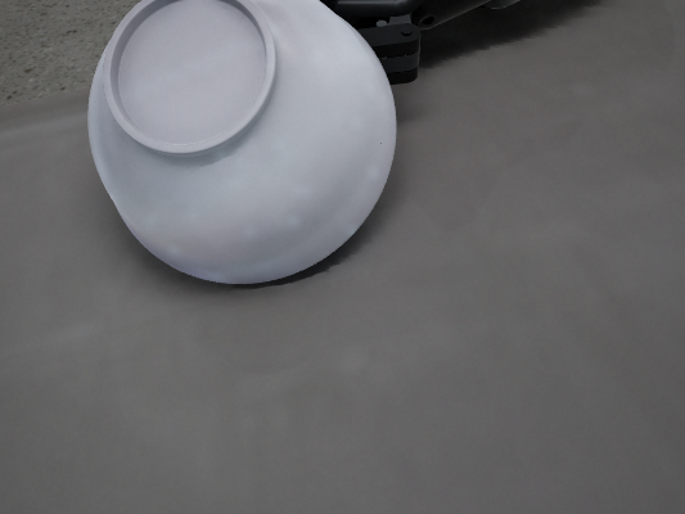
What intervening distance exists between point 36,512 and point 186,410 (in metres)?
0.059

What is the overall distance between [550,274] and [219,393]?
0.143m

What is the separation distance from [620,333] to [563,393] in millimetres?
37

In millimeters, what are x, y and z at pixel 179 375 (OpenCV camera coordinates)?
(-63, 46, 243)

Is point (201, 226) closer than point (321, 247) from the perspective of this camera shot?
Yes

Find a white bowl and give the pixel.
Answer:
[243, 197]

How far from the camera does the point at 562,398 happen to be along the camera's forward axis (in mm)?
234

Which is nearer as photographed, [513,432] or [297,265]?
[513,432]

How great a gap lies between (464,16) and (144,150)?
24.2 cm

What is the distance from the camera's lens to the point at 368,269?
0.271 m

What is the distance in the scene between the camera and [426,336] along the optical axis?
0.824ft

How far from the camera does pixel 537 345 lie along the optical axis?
24.8 centimetres

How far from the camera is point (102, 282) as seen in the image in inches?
10.63

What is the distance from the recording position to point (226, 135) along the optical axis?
20.2 centimetres

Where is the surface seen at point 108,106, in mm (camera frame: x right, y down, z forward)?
(-78, -50, 209)

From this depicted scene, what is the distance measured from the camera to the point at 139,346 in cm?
25.1

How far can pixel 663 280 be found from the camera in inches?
10.41
